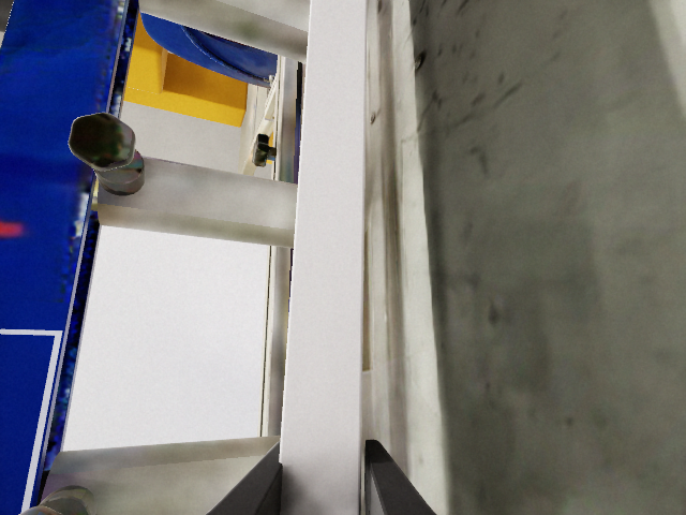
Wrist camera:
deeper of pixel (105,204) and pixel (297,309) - pixel (105,204)
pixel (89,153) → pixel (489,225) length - 21.0 centimeters
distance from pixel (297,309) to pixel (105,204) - 22.6 centimeters
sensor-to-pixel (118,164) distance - 21.4 centimeters
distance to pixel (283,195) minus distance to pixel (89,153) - 9.0 centimeters
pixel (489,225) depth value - 19.0 centimeters
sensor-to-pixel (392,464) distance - 7.4 centimeters
